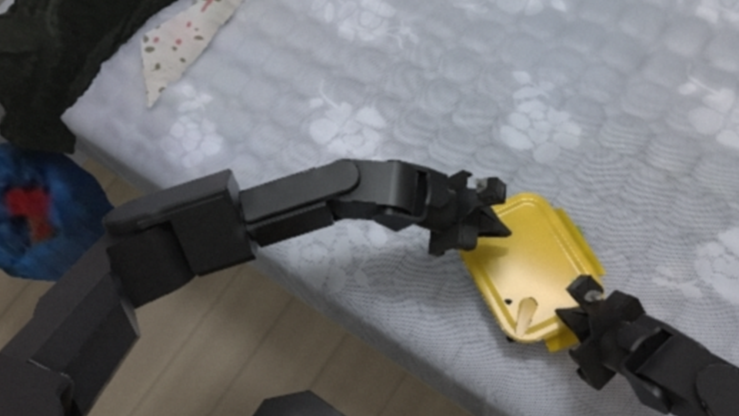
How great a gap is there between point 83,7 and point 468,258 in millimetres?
868

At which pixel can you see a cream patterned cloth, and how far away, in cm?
[216, 2], 124.8 cm

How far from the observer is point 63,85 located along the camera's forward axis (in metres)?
1.200

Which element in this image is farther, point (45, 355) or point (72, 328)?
point (72, 328)

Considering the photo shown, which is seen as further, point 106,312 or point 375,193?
point 375,193

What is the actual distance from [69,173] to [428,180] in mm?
938

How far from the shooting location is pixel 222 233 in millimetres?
780

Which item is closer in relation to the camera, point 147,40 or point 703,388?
point 703,388

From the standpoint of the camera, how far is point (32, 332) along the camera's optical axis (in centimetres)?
59.2

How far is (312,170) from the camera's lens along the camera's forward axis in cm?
79.6

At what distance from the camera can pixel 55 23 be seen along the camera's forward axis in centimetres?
118.0

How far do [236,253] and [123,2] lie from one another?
0.718 metres

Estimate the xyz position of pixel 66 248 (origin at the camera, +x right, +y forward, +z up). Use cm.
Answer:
(-61.9, 131.8, -8.2)

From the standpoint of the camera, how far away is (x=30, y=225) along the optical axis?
4.295ft

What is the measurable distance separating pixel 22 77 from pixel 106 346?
80.7cm

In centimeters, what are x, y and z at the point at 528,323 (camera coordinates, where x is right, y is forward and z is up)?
(20.6, 87.4, -15.1)

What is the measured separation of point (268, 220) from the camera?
78.7 cm

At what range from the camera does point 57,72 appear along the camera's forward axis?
1182 mm
